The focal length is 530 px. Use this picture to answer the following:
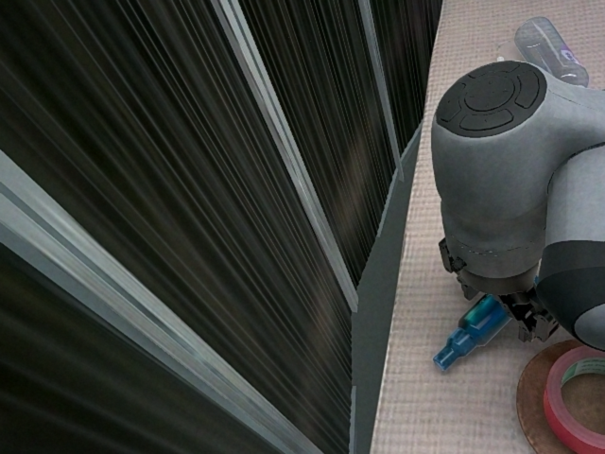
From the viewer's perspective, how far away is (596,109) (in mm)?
339

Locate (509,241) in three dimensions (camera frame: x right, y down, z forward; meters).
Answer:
(0.163, 0.011, 0.419)

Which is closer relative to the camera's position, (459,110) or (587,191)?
(587,191)

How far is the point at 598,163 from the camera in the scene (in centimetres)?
33.7

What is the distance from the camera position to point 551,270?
32.6 cm

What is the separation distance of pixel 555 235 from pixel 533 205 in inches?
1.96

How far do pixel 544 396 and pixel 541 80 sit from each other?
36.4 cm

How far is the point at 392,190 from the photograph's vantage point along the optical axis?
64.57 inches

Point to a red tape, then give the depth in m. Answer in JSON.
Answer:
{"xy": [566, 427], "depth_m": 0.504}

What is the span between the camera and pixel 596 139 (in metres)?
0.34

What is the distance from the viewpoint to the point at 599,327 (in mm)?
312

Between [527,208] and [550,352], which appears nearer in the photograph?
[527,208]

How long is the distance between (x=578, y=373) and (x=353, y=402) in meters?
0.84

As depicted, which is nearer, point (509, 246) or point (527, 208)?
point (527, 208)

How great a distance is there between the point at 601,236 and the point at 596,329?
0.06 meters

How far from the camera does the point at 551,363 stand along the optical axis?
1.912 feet

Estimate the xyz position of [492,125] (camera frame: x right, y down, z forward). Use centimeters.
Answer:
(12.0, -6.4, 33.6)

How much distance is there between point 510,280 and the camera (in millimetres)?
479
